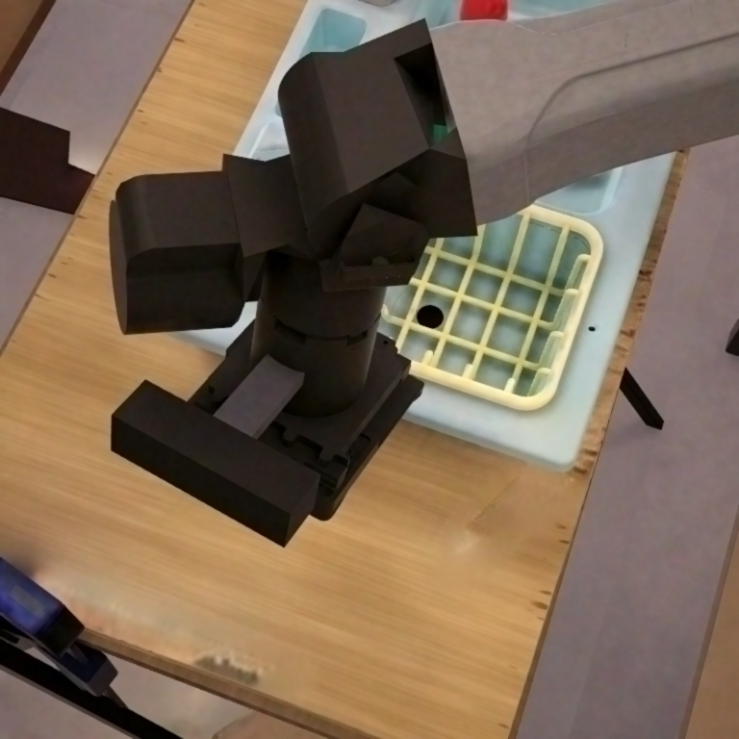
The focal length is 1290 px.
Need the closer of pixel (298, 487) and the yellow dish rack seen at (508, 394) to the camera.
pixel (298, 487)
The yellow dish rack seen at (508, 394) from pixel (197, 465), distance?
250 millimetres
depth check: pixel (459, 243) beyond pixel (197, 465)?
yes
